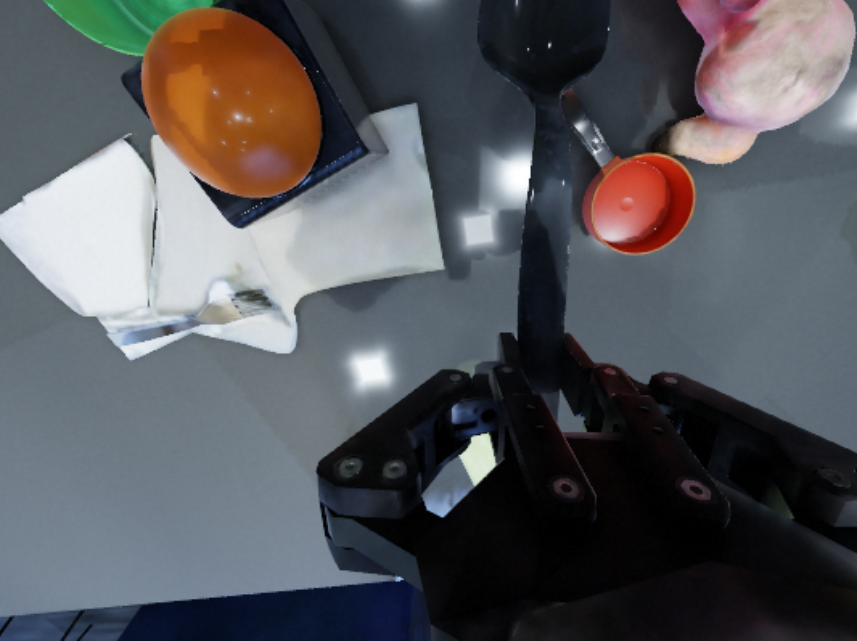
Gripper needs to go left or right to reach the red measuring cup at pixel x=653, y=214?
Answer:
right
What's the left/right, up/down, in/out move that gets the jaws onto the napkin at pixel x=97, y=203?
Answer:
left by 33.9 cm; up by 6.5 cm; forward by 14.9 cm
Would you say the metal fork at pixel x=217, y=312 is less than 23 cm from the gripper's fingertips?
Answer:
no
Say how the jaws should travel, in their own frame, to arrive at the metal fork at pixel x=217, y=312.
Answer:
left by 26.9 cm; down by 3.4 cm; forward by 15.8 cm
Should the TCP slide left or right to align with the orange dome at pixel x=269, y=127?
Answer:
left
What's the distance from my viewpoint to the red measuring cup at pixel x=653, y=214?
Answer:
around 28.9 cm
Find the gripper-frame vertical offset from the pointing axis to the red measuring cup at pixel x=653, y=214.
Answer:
up by 5.6 cm
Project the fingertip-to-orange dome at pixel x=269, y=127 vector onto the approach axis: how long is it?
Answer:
around 3.9 cm
